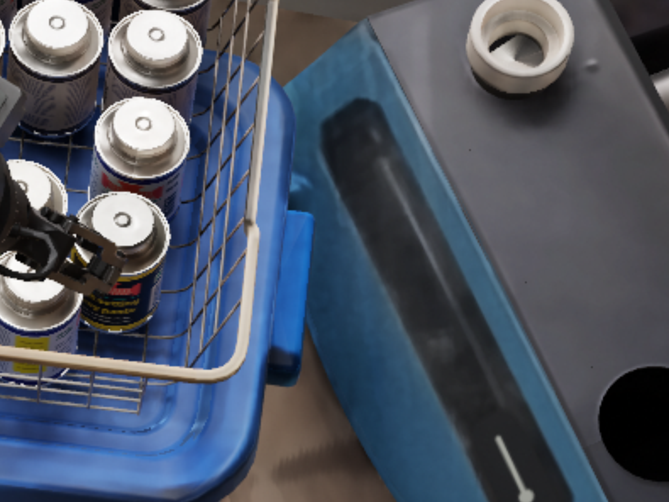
Euclidean distance the white pipe fitting at (546, 50) to the wire basket at (253, 229) (meters) = 0.4
point (319, 80) depth value (meters) = 2.5
the wire basket at (253, 229) observed depth (meters) = 2.2
lens-to-silver top can at (66, 66) distance (meters) = 2.4
point (536, 460) distance from the silver top can at (66, 66) (meters) = 0.4
